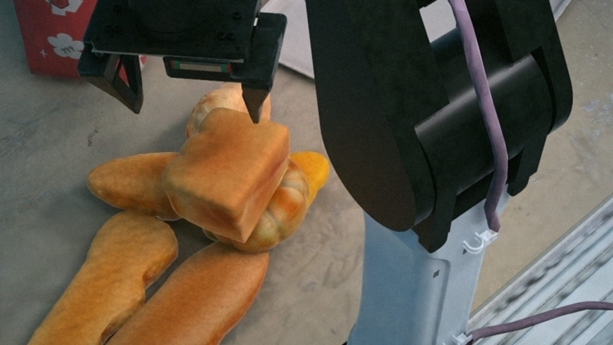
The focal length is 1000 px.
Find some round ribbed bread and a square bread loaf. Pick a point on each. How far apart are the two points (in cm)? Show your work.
Round ribbed bread: pixel (288, 199), depth ≈ 80.6 cm
Square bread loaf: pixel (205, 176), depth ≈ 76.4 cm
Difference in the image plane ≈ 6.6 cm
Depth difference = 80.6 - 76.4 = 4.2 cm
Total distance = √(difference in the image plane² + depth difference²) = √(6.6² + 4.2²) = 7.8 cm
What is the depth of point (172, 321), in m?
0.774
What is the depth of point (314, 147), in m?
0.941
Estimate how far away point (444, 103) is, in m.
0.396
